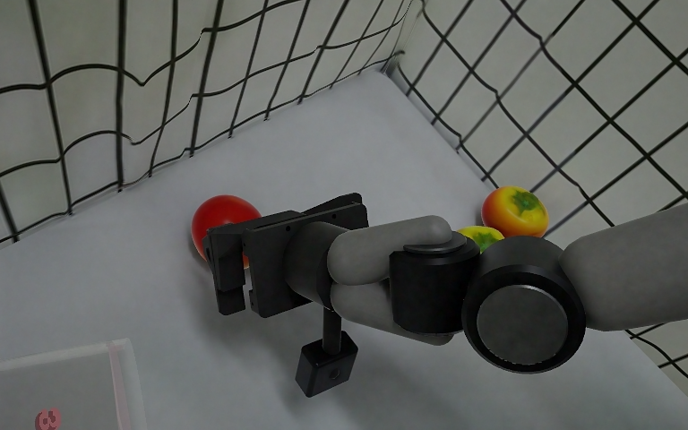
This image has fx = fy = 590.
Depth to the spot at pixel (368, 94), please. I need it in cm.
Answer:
75.6
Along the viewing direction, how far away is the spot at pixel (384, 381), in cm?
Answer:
56.1
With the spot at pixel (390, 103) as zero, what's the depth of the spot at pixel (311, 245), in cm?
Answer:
-35.8
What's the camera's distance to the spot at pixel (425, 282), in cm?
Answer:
35.1
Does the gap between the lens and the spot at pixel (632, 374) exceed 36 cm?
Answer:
Yes.
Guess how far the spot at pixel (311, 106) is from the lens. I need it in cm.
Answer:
71.1
